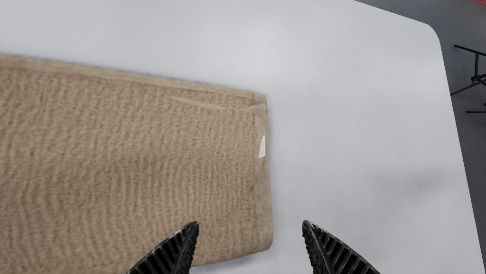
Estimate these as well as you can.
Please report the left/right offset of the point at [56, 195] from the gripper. Left 144 millimeters.
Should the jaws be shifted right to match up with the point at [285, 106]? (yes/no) Yes.
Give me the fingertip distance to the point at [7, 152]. Approx. 181 millimeters.
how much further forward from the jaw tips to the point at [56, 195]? Approx. 25 millimeters.
